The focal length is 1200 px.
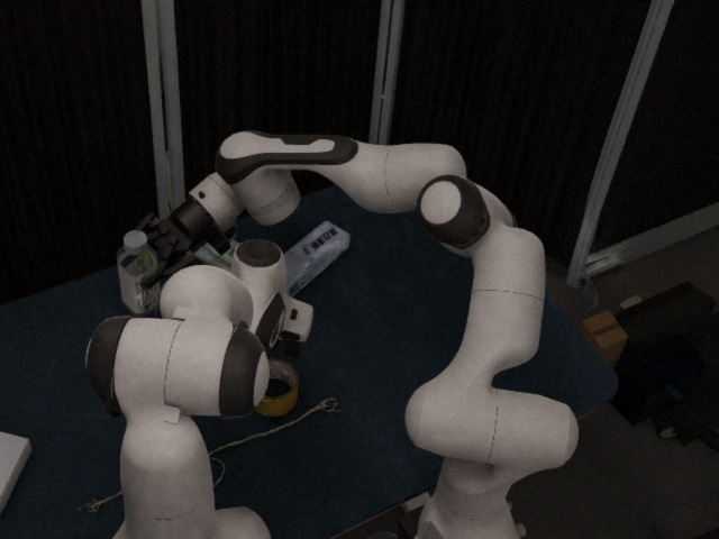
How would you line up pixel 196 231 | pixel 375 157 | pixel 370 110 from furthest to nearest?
pixel 370 110
pixel 196 231
pixel 375 157

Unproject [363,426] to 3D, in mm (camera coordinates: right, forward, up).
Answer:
(7, 2172, -283)

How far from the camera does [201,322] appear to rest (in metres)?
1.44

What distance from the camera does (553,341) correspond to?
2.33 m

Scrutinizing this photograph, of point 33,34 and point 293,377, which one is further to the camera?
point 33,34

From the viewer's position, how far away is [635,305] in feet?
10.12

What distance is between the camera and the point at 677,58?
9.133ft

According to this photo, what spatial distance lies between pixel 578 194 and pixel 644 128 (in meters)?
0.27

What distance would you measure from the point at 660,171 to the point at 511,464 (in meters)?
1.58

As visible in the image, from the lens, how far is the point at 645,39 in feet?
8.85

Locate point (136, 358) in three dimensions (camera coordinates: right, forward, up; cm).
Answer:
(-25.9, 139.8, -10.4)

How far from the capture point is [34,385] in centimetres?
217.2

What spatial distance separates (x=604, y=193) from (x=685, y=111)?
283mm

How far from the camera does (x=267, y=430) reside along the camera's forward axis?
2.15m

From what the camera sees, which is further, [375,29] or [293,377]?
[375,29]

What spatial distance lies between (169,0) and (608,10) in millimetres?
975

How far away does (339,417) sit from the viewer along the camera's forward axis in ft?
7.15
